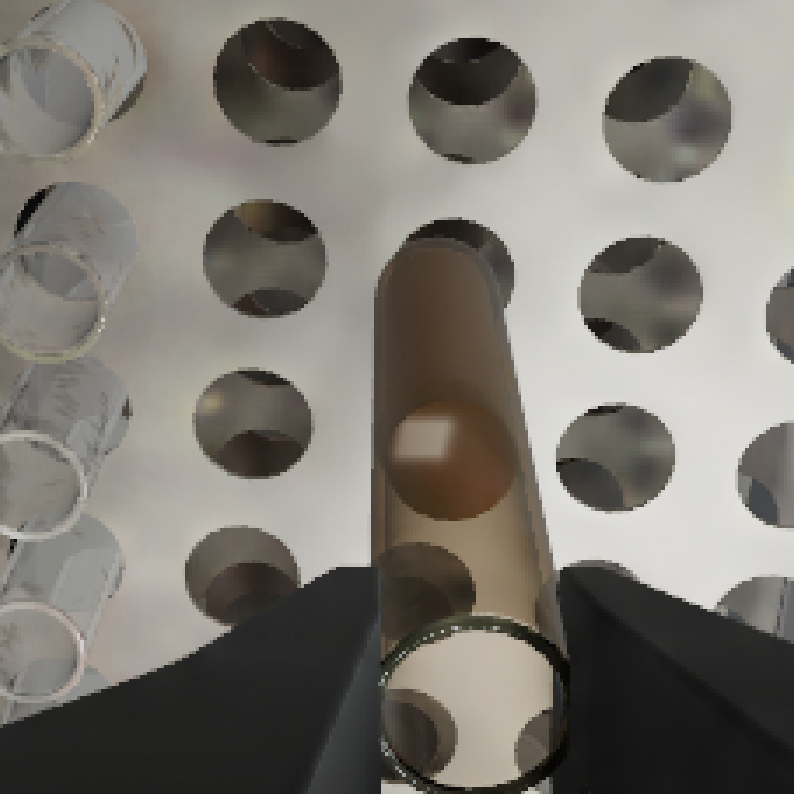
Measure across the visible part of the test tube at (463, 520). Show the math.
Real size: about 1.1 cm
Edge pixels: (371, 525), (545, 516)
Size in the image = sqrt((545 - 371)^2 + (525 - 516)^2) = 174 px
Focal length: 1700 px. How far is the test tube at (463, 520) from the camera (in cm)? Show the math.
Depth = focal length * real size / size in the image = 1700 * 1.1 / 174 = 10.7 cm
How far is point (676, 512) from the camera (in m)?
0.18
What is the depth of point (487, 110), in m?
0.20
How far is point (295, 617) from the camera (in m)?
0.08
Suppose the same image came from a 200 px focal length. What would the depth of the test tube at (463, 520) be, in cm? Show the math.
Depth = focal length * real size / size in the image = 200 * 1.1 / 174 = 1.3 cm
